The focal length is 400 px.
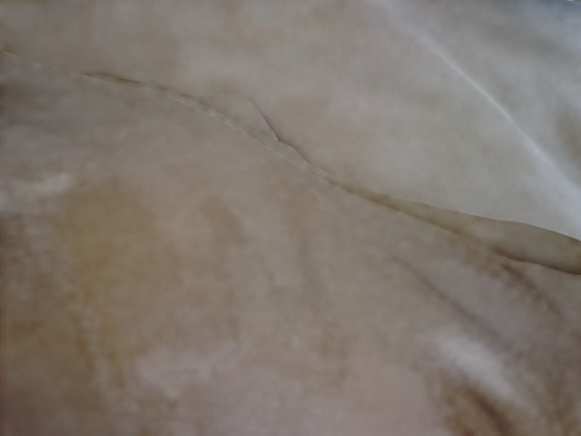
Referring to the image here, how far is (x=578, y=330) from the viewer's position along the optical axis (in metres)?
0.226

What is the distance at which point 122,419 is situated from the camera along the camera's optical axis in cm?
20.4

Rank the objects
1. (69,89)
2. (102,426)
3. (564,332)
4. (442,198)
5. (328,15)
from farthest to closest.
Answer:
(328,15)
(442,198)
(69,89)
(564,332)
(102,426)

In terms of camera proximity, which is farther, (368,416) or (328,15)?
(328,15)

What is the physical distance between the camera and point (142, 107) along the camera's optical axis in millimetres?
335

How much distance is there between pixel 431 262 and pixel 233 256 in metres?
0.124

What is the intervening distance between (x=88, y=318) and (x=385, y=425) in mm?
169

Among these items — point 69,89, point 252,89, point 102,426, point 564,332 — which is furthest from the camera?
point 252,89

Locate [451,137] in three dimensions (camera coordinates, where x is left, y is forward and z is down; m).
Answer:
(-0.193, 0.482, -0.096)

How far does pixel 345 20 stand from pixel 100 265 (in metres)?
0.486

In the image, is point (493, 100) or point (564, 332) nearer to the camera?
point (564, 332)

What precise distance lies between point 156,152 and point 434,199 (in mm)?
309

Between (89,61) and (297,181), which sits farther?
(89,61)

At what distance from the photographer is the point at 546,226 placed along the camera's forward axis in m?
0.449

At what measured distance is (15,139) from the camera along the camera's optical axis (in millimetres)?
270

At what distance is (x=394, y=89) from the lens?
509 mm

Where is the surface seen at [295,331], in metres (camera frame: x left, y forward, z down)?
(-0.003, 0.226, 0.064)

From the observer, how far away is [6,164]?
0.841 feet

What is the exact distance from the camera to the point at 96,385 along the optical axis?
8.16 inches

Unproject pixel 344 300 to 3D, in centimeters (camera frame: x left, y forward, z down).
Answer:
(-3.2, 23.6, 4.8)

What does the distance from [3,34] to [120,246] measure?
0.496 m

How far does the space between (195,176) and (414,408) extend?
0.200 metres

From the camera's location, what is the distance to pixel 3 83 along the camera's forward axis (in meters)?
0.327
